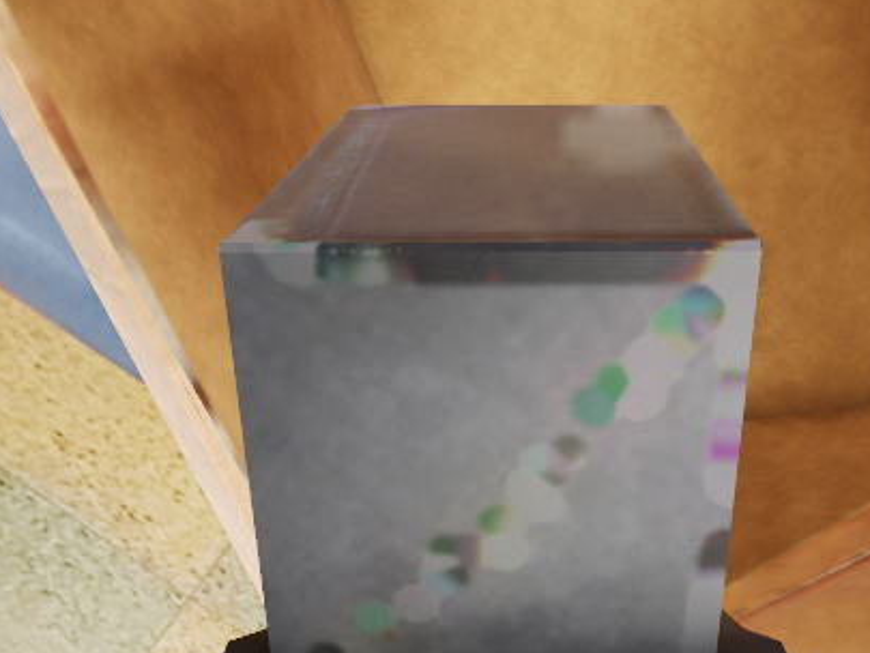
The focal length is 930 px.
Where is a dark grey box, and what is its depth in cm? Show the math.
Position in the image: (501, 458)
Opposite edges: (240, 415), (742, 415)
Span in pixels = 742 − 240 = 502 px
True span ≈ 7.0 cm
Distance from the camera = focal length × true span / span in pixels = 930 × 7.0 / 502 = 13.0 cm
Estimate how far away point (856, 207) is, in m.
0.521
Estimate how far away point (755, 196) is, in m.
0.531
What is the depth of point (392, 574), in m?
0.142
